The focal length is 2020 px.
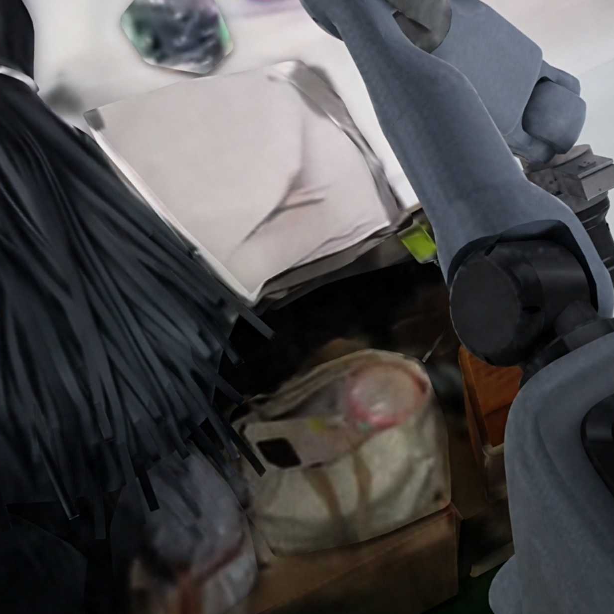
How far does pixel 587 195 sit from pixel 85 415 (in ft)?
1.93

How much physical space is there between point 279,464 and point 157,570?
199mm

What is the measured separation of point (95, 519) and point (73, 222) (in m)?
0.33

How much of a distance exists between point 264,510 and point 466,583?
0.47 metres

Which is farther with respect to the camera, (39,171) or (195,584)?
(195,584)

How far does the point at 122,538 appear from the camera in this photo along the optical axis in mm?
2461

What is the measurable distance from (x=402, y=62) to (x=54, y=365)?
25.75 inches

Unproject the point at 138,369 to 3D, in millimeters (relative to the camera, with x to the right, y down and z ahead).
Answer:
(-184, 68, 2202)

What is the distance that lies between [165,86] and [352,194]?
0.26 m

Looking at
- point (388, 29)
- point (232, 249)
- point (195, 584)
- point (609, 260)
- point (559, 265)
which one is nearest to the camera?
point (559, 265)

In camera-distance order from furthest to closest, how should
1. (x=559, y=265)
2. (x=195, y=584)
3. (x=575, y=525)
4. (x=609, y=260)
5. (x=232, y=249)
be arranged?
(x=195, y=584) → (x=232, y=249) → (x=609, y=260) → (x=559, y=265) → (x=575, y=525)

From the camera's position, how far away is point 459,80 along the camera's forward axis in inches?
67.65

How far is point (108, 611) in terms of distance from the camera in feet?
8.46

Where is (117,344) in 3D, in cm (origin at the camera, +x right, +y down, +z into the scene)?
(-20.6, 4.0, 220.1)

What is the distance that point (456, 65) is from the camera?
1.90 metres

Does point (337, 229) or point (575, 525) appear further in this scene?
point (337, 229)

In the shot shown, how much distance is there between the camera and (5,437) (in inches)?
86.10

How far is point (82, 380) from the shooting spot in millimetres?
2188

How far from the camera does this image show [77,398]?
85.86 inches

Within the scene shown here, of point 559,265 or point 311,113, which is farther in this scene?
point 311,113

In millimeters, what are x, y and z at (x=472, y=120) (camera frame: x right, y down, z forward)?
(139, -156, 1696)

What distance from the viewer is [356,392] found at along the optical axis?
254.4 centimetres

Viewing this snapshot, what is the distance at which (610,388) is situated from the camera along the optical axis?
1.53m
